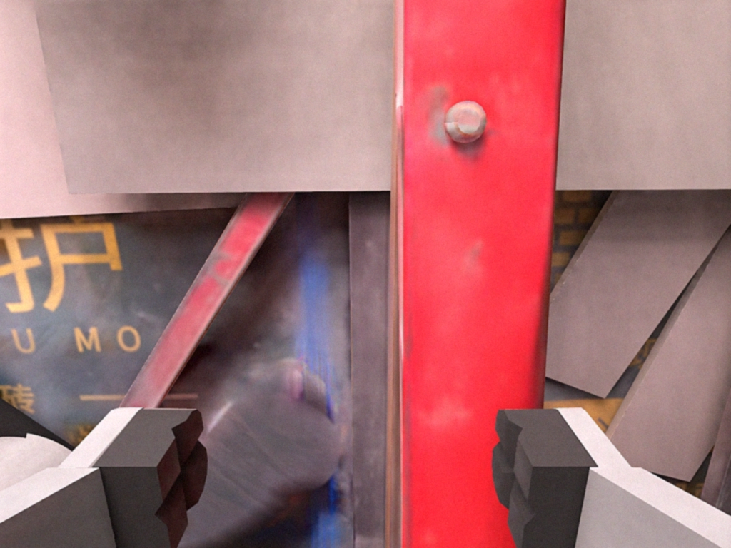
Q: Depth to the point at column 108, row 361, please.
A: 415 mm
Q: Determine the distance from the point at column 208, row 244 to the point at column 108, row 361.
A: 157 mm
Q: Checking: how far is the point at column 255, row 212 from my camera right now?
A: 334 mm
Q: Is the point at column 208, row 244 in front of the point at column 447, row 256, as seen from the camera? Yes or no?
A: No
Q: What's the camera's distance to the point at column 79, row 357?
A: 414 mm
Q: How far from the point at column 222, row 94 is the point at column 151, row 393?
A: 260 mm
Q: how far away is the point at column 222, row 94 from the camera in this shot
A: 297 mm
Q: What depth would a depth sensor at the camera report for the point at column 151, row 393?
A: 387 mm
